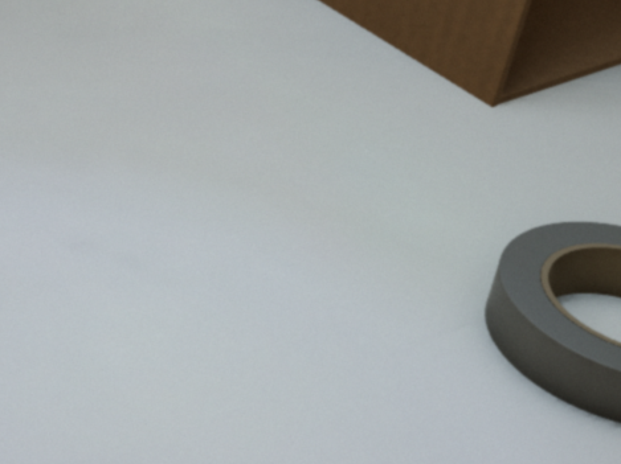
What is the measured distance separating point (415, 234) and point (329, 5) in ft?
0.562

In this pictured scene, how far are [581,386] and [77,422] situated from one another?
16.6 cm

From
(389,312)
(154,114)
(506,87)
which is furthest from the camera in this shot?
(506,87)

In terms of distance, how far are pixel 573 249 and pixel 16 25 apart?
233 millimetres

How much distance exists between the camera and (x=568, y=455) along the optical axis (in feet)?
2.486

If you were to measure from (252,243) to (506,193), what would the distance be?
0.116 metres

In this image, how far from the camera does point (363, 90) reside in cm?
93.9

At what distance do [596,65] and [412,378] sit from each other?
262mm

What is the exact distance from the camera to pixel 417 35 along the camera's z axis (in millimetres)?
967

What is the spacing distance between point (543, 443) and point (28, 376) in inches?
6.31

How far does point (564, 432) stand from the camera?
2.519 feet

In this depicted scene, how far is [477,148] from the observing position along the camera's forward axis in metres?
0.919

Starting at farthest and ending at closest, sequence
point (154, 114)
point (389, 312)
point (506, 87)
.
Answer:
point (506, 87) > point (154, 114) > point (389, 312)

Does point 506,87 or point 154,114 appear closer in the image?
point 154,114

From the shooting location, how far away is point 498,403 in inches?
30.45

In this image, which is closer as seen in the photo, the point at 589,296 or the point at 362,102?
the point at 589,296

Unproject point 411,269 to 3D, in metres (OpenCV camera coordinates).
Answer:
(0.034, 0.013, 0.832)

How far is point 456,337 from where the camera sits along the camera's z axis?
31.55 inches

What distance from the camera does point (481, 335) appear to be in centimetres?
80.6

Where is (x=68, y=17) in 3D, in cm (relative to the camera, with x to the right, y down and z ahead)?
(-9.2, -8.2, 93.5)

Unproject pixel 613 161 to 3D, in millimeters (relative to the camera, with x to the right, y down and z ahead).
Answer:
(114, -26, 935)

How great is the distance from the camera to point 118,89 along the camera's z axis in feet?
2.937
